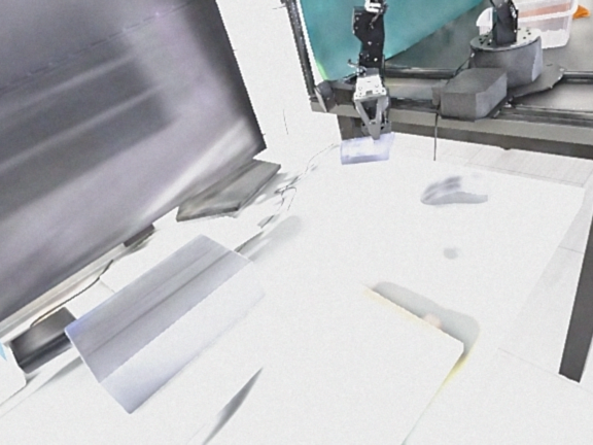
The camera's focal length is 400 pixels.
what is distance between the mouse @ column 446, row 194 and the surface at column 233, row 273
32 centimetres
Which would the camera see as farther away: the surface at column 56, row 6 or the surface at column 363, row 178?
the surface at column 363, row 178
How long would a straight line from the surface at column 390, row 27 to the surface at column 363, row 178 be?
66 centimetres
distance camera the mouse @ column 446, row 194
56 centimetres
